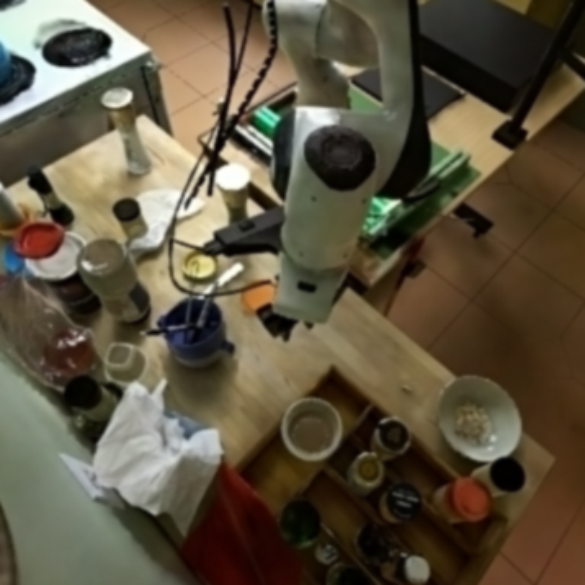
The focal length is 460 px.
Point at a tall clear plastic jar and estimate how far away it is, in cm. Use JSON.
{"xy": [107, 260], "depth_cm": 74.2}
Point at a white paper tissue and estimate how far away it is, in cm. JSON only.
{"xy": [157, 486], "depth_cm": 54.7}
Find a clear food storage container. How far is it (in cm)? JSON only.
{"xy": [314, 422], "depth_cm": 79.9}
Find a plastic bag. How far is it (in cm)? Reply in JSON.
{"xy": [59, 360], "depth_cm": 76.2}
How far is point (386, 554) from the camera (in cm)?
62.6
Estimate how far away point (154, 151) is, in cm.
113.0
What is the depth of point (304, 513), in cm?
57.0
